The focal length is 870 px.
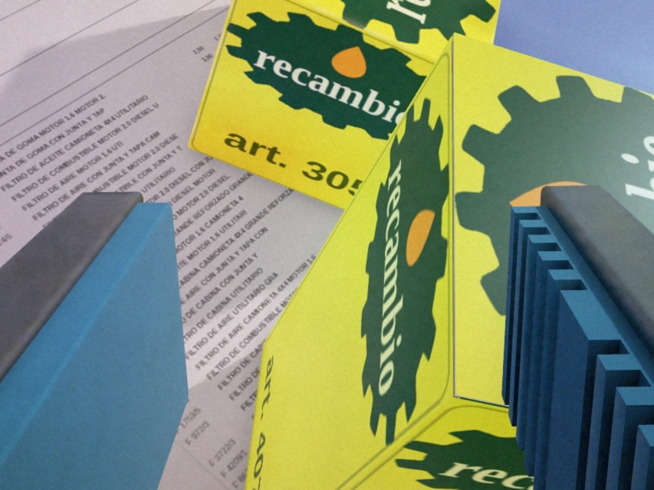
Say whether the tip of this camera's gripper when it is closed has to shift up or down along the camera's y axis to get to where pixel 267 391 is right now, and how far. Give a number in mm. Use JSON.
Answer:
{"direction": "down", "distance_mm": 36}

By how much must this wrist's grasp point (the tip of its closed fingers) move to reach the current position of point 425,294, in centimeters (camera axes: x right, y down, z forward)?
(1.4, 0.3, 5.6)

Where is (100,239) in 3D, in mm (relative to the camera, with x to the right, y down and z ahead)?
(-18, 0, 71)

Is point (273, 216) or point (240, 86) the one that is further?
point (273, 216)

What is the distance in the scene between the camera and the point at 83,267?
66mm

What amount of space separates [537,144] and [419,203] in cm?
2.3

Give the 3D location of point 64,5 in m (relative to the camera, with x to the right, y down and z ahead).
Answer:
(-0.096, -0.087, 0.321)

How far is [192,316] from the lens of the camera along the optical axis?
10.73 inches

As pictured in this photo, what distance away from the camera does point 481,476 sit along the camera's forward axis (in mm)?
148

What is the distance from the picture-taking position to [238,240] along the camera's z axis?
292 mm

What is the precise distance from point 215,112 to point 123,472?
23.0 cm

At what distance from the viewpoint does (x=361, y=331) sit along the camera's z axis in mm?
173

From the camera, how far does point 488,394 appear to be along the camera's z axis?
4.82 inches

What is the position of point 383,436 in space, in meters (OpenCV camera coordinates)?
(0.009, 0.032, 0.146)

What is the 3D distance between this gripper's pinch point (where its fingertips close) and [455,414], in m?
0.048

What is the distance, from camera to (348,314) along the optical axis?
185mm

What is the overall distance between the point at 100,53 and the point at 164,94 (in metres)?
0.027

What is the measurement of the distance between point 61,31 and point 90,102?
3.2 centimetres

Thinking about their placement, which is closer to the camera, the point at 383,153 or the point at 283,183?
the point at 383,153

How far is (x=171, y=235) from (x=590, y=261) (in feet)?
0.126

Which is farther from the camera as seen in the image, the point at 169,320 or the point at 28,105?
the point at 28,105

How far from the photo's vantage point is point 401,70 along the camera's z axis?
253 millimetres

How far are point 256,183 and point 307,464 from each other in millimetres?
138

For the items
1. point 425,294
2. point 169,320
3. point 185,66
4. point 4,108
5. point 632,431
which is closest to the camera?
point 632,431

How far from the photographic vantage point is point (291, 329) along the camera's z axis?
237mm

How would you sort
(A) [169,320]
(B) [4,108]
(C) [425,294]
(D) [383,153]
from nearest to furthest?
1. (A) [169,320]
2. (C) [425,294]
3. (D) [383,153]
4. (B) [4,108]

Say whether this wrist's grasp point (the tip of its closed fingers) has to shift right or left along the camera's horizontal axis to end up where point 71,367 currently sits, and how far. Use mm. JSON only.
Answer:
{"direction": "left", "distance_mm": 17}
